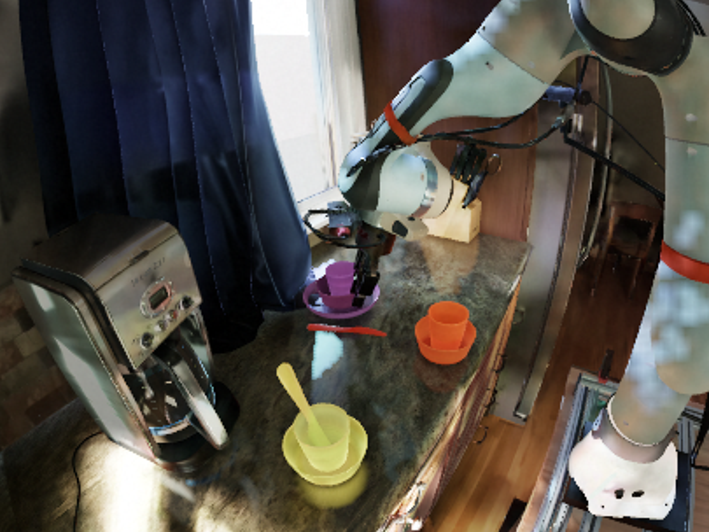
distance camera point <613, 478>
In centimetres, please. Say it as you would aloud. Thirty-seven centimetres
Is the silver coffee maker at <111, 308> out past 70 centimetres from the camera? No
Distance of the orange cup at <454, 314> from the lens? In centimetres, please. Say it as you would aloud. Sixty-nine centimetres
distance the orange cup at <454, 314> and point <613, 478>
In centimetres, please. Say it as you would aloud. Forty-three centimetres
Quick one: depth of the yellow utensil at <314, 433>? In centimetres, please. Say it as you would aloud. Forty-seven centimetres
Can you tell me which is farther away, the yellow green cup at <321, 459> or point <242, 35>? Point <242, 35>
Compare the depth of point <76, 111> and point <634, 503>; which is closer to the camera? Point <634, 503>
